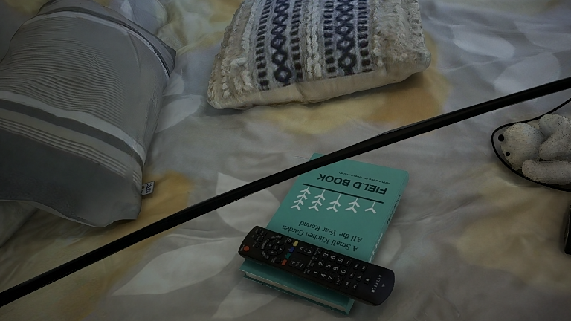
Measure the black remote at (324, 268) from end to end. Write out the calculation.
Actual size ≈ 21.3 cm
Edges: (242, 241), (391, 291)
Apparent size = sqrt((391 - 242)^2 + (291 - 241)^2) = 157 px
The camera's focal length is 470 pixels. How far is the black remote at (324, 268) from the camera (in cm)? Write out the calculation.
Depth = focal length * actual size / apparent size = 470 * 21.3 / 157 = 63.8 cm
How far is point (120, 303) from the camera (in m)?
0.70
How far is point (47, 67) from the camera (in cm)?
92.3
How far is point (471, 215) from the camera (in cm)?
66.7
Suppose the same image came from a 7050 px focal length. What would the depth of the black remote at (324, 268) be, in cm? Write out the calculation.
Depth = focal length * actual size / apparent size = 7050 * 21.3 / 157 = 956.5 cm
